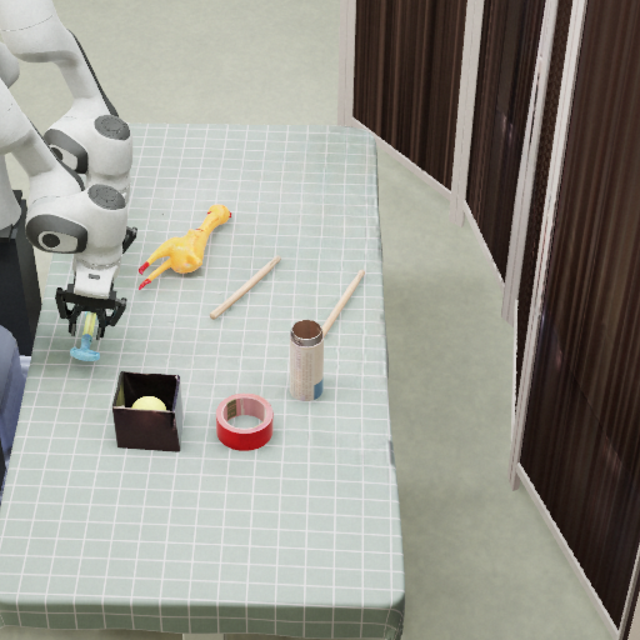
Operator: What's the depth to the red tape roll @ column 245, row 401?
Robot: 273 centimetres
Operator: How much distance separates the camera from the black box @ column 169, row 434?
Robot: 265 centimetres
Operator: Which is nearest the camera out of the orange rubber chicken @ column 191, row 254 and point column 261, row 626?
Robot: Point column 261, row 626
Operator: Quick one: depth of point column 385, row 481?
Robot: 263 centimetres
Operator: Is it point column 530, row 599 or point column 340, row 560 that's farther from the camera?
Robot: Point column 530, row 599
Operator: Work out how far point column 500, row 586 is from the camera's viewpoint.
Robot: 337 centimetres
